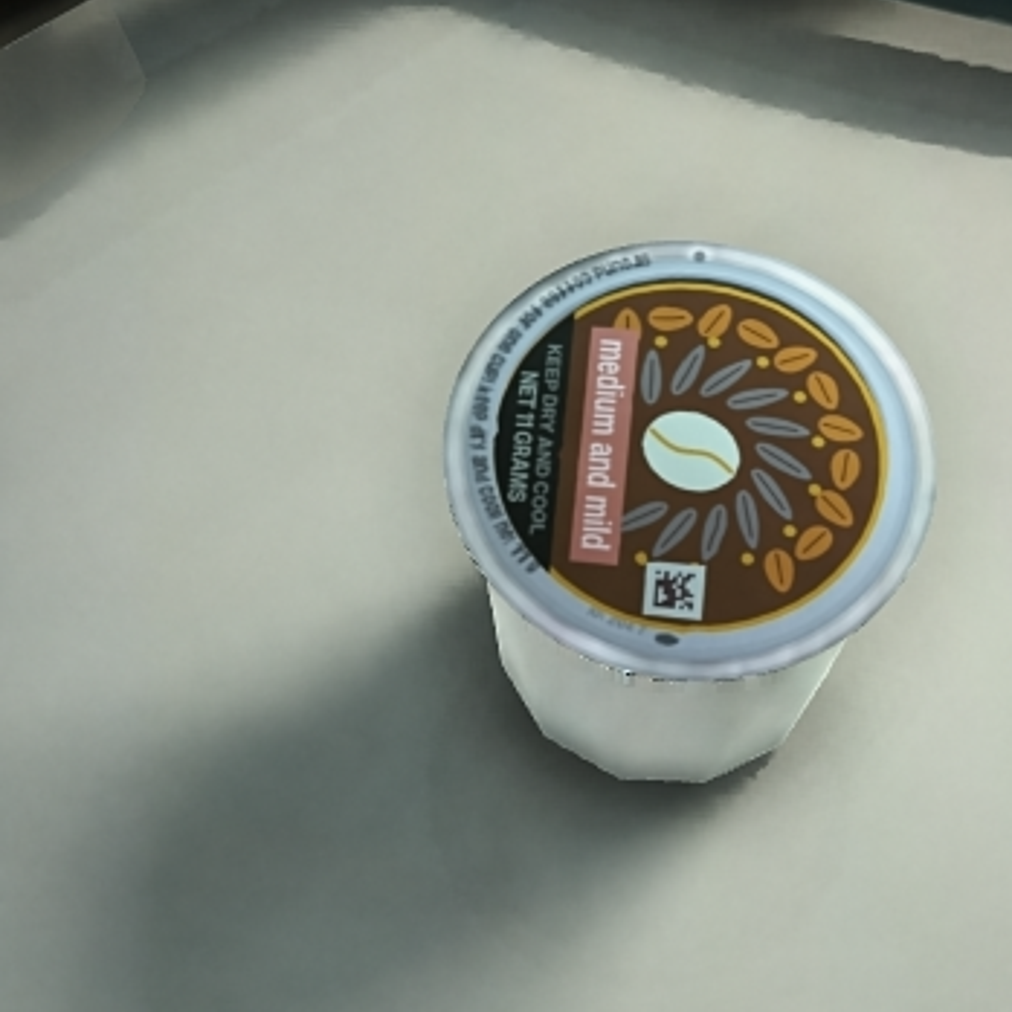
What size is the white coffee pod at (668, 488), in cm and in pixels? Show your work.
Real size ≈ 5.4 cm
Edges: (518, 689), (824, 281)
Size in the image = √((824 − 518)² + (689 − 281)²) = 510 px
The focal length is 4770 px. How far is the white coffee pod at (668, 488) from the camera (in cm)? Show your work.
Depth = focal length × real size / size in the image = 4770 × 5.4 / 510 = 50.5 cm
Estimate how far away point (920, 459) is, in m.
0.486
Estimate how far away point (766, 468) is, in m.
0.483
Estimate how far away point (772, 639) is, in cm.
47.6
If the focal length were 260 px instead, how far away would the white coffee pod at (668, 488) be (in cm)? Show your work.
Depth = focal length × real size / size in the image = 260 × 5.4 / 510 = 2.8 cm
